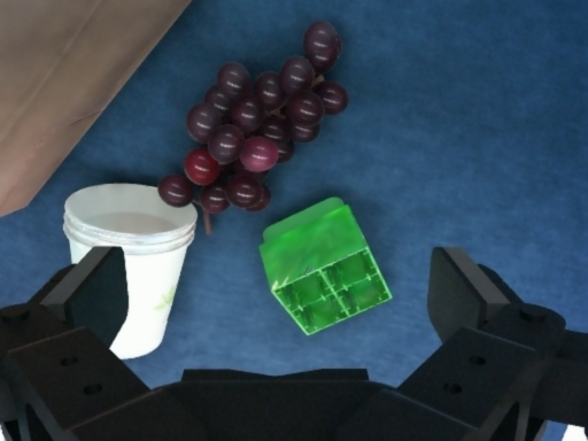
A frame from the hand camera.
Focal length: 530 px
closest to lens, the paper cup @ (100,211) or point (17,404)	point (17,404)
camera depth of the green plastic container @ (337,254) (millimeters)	310
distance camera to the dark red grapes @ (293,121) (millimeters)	312
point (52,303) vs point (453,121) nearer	point (52,303)
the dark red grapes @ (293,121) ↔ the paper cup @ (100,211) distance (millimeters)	140
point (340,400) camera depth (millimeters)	81
